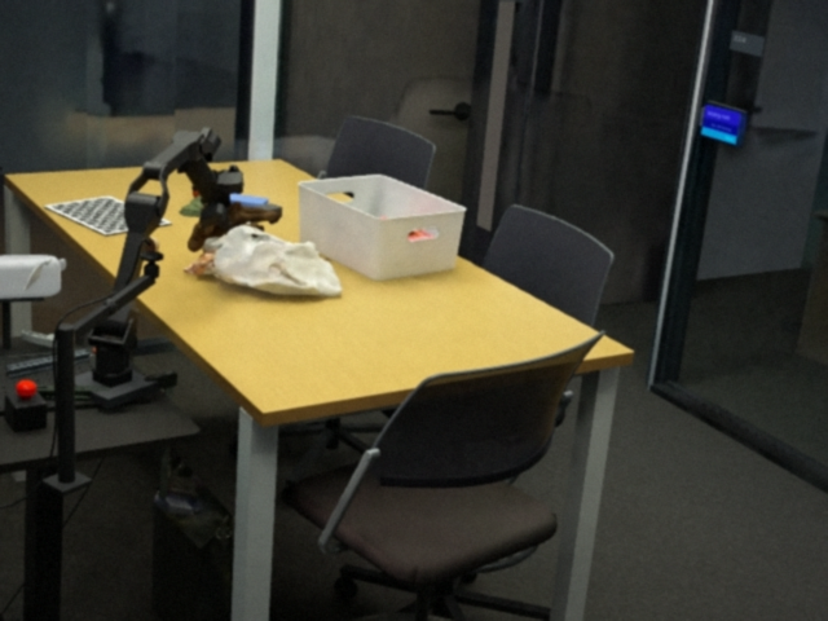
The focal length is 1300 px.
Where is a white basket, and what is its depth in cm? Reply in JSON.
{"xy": [388, 258], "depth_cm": 322.1}
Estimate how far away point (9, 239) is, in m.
3.92
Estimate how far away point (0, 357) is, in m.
2.91
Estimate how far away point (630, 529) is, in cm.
422.9
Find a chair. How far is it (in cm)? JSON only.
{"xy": [384, 512], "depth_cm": 259.0}
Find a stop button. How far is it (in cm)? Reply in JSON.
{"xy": [18, 410], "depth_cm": 258.3}
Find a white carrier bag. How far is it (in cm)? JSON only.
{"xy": [247, 263], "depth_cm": 304.3}
